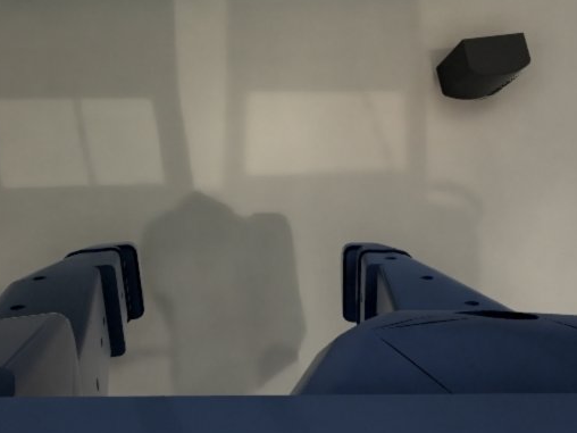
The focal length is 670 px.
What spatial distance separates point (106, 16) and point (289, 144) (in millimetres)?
52

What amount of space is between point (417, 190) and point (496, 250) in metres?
0.02

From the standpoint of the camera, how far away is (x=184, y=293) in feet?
0.48

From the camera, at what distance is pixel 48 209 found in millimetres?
146

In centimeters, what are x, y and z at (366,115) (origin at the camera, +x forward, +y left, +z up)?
(16.3, -1.9, 2.5)

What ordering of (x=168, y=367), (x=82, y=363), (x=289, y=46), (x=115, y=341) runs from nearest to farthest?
(x=82, y=363), (x=115, y=341), (x=168, y=367), (x=289, y=46)

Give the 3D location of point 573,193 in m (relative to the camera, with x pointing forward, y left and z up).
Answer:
(0.169, -0.072, 0.006)

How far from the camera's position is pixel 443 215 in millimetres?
162

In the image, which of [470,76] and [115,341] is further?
[470,76]

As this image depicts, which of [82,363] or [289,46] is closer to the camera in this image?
[82,363]

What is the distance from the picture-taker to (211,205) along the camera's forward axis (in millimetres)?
152

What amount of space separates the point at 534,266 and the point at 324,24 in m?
0.08

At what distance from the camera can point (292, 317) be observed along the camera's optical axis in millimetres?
150

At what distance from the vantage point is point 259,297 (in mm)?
150

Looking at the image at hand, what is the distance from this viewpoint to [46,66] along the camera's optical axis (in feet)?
0.50

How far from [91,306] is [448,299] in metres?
0.04

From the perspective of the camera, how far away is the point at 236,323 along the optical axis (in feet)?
0.48
